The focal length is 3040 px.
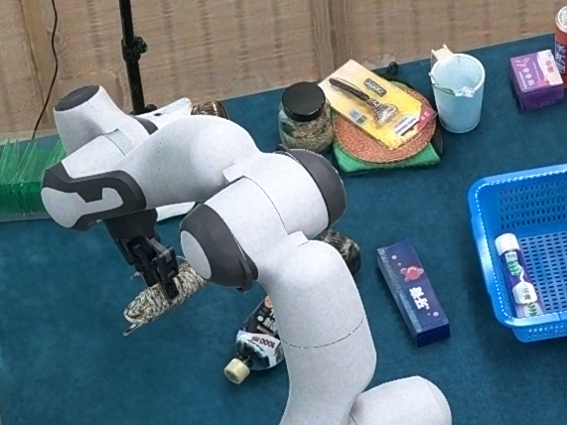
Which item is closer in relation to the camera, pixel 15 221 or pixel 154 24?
pixel 15 221

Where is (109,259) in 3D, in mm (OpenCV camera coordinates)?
(-256, 70, 4493)

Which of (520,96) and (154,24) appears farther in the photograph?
(154,24)

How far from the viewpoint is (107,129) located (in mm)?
4082

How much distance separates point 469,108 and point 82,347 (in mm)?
678

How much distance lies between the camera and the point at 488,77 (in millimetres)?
4645

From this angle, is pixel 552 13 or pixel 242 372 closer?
pixel 242 372

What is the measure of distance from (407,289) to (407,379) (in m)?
0.512

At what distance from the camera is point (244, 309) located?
4.421 m

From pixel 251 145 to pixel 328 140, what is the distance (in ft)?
2.548

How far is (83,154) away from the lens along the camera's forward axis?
405.9 cm

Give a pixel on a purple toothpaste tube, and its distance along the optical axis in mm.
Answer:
(518,280), 4377 mm

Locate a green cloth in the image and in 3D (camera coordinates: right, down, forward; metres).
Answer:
(357, 168), at (0.111, -0.066, 4.532)

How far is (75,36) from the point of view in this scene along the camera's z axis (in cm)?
535.0

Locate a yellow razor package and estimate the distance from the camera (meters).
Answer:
(364, 113), 4.576 meters

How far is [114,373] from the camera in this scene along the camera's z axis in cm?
437.1

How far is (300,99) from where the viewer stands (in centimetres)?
451.6

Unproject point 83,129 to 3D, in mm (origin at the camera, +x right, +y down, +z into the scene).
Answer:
(-270, -112, 4115)

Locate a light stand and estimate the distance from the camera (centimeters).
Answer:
[129,50], 491.9 centimeters

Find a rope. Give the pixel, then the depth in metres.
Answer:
(147, 303), 4.280 metres

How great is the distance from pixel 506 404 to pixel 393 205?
39.2 cm

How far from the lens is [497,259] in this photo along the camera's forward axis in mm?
4420
